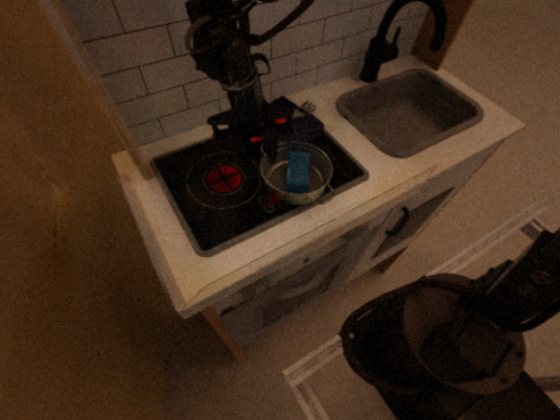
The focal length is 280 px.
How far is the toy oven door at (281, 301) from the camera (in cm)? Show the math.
Physical size ≈ 32.9 cm
Opposite edges: (229, 332), (364, 252)
Size in pixels = √((364 - 229)² + (332 - 252)²) = 157 px
Depth = focal length · physical size / size in pixels = 280 · 32.9 / 157 = 58.7 cm
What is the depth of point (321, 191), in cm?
38.3
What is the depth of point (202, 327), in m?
0.97
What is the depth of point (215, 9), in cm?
18.3
